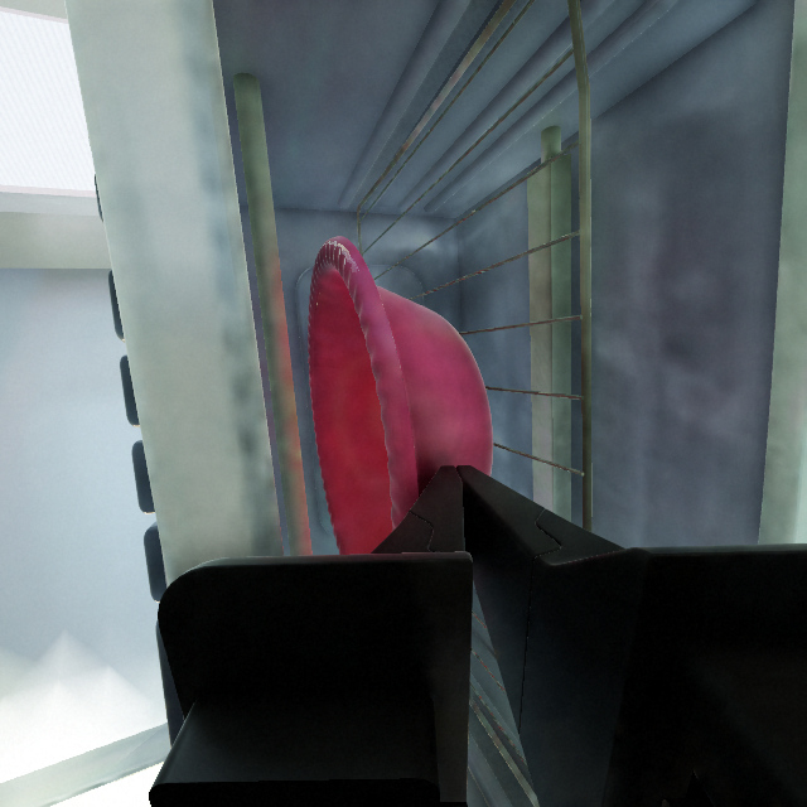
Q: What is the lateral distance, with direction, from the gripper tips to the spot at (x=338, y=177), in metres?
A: 0.051 metres left
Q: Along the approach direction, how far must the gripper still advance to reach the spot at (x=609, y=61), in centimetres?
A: 7.1 centimetres
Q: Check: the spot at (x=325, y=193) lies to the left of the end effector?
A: yes
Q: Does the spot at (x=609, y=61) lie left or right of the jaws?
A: right
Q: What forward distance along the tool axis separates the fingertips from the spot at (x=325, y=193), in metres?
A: 0.160 metres
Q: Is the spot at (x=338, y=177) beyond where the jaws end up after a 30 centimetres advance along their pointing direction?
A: no
